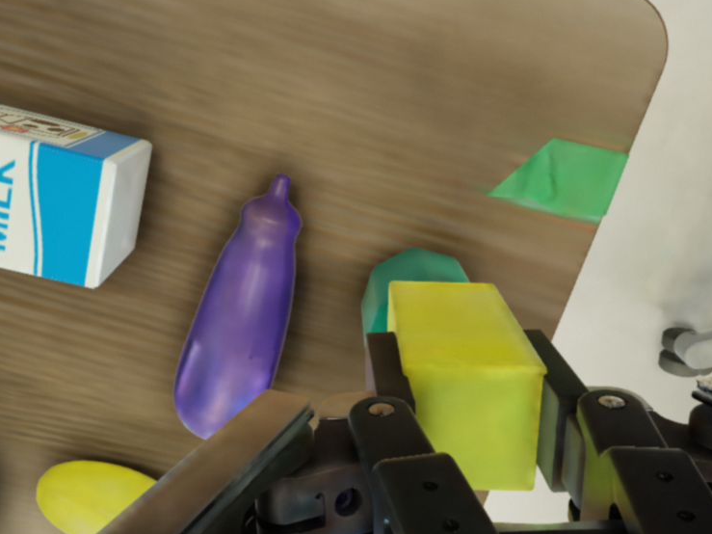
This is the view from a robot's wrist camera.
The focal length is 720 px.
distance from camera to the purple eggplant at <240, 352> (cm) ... 22.5
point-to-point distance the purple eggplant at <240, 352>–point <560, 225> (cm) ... 11.7
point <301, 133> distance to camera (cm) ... 23.6
